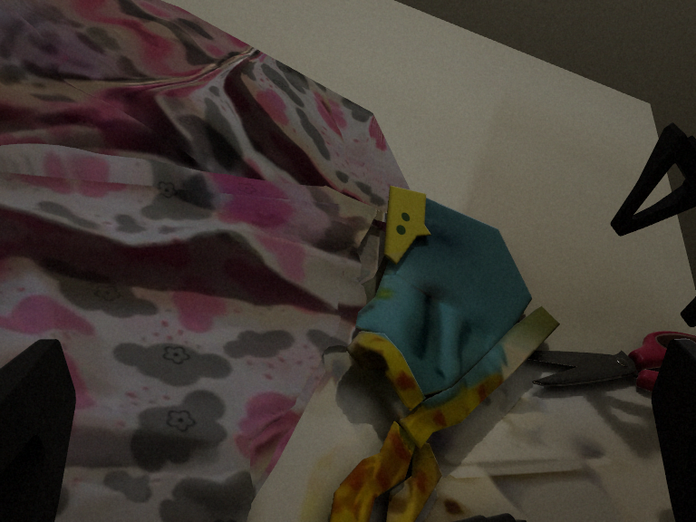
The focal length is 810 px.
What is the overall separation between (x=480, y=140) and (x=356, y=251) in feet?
1.25

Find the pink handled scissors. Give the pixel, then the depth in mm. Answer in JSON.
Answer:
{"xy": [599, 369], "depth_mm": 585}

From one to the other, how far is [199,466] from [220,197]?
266 millimetres

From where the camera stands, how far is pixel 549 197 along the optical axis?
85.3cm

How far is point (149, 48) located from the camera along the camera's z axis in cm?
79.4

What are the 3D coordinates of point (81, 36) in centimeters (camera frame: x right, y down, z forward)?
(-24.9, -20.9, 75.9)

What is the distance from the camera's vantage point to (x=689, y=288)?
773 millimetres

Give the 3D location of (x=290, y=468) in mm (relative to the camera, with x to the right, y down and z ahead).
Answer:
(-30, 108, 425)

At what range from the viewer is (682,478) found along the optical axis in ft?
0.40

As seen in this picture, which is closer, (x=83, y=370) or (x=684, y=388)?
(x=684, y=388)

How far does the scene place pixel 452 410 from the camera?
46.5 cm

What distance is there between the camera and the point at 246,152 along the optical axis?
695 mm

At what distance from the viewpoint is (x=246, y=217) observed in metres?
0.61

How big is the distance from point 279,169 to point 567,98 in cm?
64.9

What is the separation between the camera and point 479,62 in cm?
120.5

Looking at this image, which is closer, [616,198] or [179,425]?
[179,425]

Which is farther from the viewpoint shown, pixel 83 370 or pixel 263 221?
pixel 263 221

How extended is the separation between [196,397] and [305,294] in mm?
134
